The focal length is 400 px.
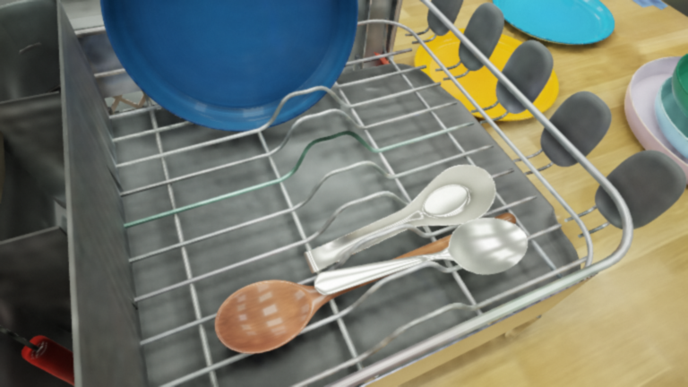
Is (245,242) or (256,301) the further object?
(245,242)

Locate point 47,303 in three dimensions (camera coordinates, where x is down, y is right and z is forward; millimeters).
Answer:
(60, -161, 219)

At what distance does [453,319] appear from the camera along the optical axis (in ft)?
0.969

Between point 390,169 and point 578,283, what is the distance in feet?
0.548

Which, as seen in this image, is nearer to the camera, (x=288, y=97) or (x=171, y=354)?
(x=171, y=354)

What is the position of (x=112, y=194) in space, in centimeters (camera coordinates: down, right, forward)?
(0.1, -16.2, 28.2)

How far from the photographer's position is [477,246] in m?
0.300

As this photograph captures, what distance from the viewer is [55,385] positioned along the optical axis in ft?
0.719

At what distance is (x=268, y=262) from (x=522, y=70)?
0.252 metres

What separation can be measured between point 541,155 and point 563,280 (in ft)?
0.850

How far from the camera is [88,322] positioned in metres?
0.169

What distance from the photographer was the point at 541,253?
0.999 feet

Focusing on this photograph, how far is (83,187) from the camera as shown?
0.217 m

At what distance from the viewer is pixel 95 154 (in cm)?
26.4

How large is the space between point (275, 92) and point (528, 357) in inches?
11.99

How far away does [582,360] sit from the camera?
311 millimetres

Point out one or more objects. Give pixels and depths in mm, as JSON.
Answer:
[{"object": "silver spoon", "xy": [505, 248], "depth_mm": 298}, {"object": "brown wooden spoon", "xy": [259, 321], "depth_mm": 259}, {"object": "red cylinder", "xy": [60, 360], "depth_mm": 196}]

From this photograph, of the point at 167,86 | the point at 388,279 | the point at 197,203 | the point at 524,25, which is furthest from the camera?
the point at 524,25
